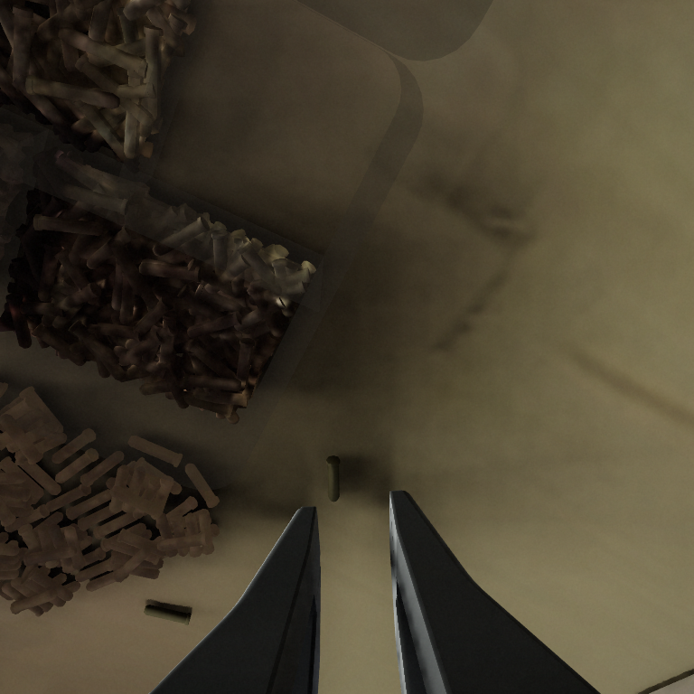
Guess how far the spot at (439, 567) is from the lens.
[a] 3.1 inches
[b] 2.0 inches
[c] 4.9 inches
[a] 3.1 inches
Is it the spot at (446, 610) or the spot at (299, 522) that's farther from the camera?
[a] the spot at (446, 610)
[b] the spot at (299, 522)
[b] the spot at (299, 522)
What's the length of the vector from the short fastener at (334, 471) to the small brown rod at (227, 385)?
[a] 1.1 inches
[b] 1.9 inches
[a] 1.1 inches
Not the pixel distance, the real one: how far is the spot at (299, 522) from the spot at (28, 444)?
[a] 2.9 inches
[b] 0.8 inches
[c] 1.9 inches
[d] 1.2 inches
[c] 1.9 inches
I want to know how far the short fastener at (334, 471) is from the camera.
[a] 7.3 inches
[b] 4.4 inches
[b] 4.4 inches
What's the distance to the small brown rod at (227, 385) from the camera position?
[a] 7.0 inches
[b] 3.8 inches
[b] 3.8 inches
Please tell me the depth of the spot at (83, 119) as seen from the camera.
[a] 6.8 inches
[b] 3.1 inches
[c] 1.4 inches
[b] 3.1 inches
